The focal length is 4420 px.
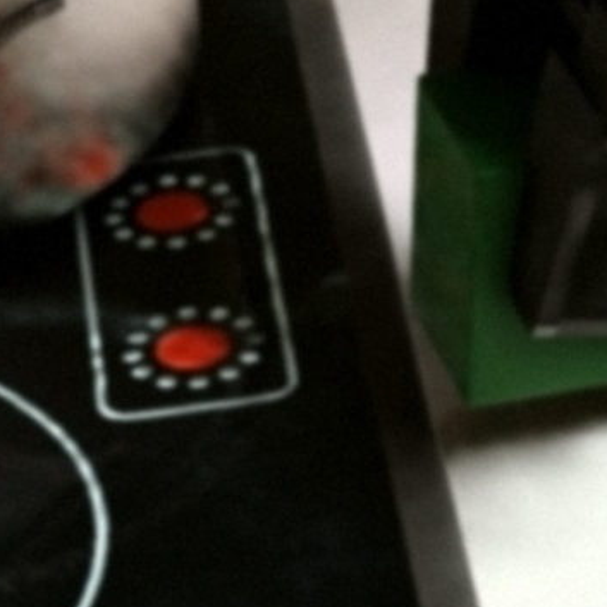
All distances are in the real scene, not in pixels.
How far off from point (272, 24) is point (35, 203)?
0.071 metres

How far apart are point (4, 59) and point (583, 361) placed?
9.9 cm

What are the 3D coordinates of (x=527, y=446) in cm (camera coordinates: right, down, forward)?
(3.1, 2.0, 61.0)

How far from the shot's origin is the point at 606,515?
0.595 metres

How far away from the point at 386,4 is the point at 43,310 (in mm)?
102

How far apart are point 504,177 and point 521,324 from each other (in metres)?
0.024

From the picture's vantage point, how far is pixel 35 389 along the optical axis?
0.625m

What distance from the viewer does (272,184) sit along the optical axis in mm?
665

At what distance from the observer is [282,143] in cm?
67.4

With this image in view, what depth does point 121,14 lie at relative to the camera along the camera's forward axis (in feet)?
2.127

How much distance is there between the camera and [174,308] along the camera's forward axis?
639 mm

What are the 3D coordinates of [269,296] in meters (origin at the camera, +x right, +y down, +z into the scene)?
(-0.005, -0.001, 0.639)

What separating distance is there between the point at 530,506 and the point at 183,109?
0.380ft

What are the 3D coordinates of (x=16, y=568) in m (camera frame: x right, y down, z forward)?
(-0.038, 0.035, 0.590)

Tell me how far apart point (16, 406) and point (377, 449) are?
0.176ft

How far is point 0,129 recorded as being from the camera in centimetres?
64.0

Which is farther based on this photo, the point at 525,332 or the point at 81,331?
the point at 81,331

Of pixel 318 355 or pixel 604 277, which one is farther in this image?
pixel 318 355

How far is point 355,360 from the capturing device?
624 mm

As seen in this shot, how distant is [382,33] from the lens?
2.323ft
